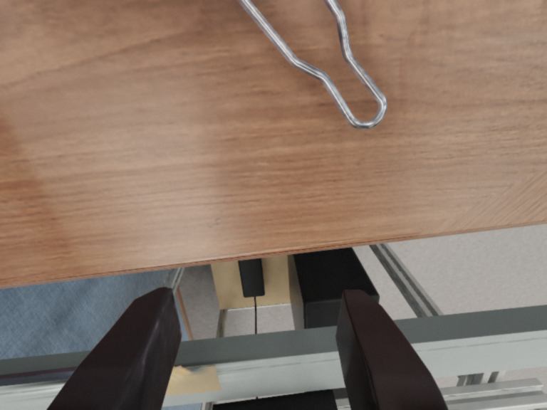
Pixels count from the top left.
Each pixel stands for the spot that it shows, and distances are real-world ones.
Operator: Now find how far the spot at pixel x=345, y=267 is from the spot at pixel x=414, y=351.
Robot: 42.8cm
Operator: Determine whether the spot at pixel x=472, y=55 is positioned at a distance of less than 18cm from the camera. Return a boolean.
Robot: true
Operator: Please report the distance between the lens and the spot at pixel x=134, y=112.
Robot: 11.3cm
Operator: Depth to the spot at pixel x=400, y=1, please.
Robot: 10.3cm
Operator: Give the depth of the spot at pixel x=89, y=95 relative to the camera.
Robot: 10.9cm
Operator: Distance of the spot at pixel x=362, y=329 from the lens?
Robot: 7.4cm
